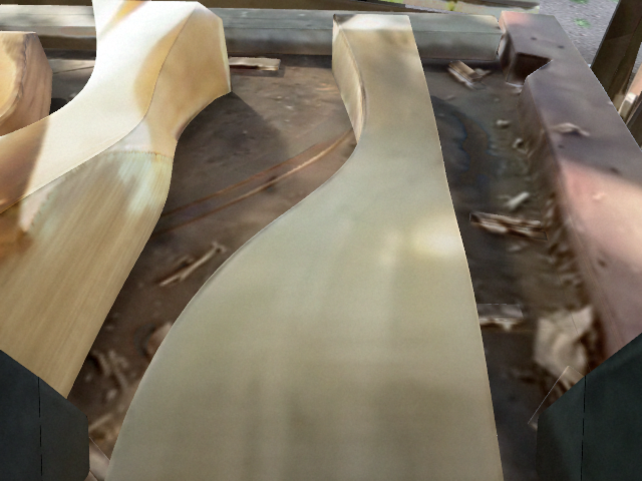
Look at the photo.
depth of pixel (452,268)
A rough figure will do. Around 9 cm.
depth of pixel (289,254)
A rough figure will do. Around 9 cm.
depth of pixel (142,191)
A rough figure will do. Around 17 cm.
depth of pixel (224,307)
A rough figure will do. Around 8 cm.
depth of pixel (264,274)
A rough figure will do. Around 9 cm.
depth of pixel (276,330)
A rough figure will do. Around 7 cm.
